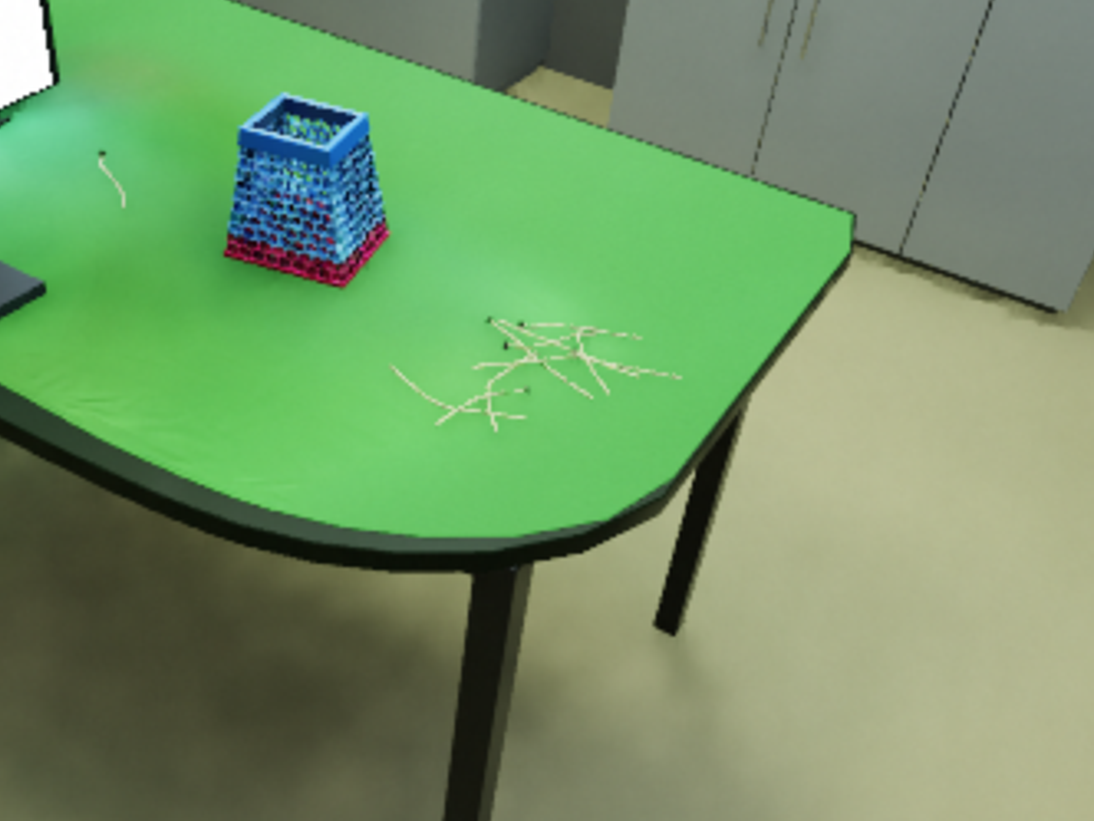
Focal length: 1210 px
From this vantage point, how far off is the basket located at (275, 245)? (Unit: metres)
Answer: 1.28
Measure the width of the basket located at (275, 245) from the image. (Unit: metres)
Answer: 0.16
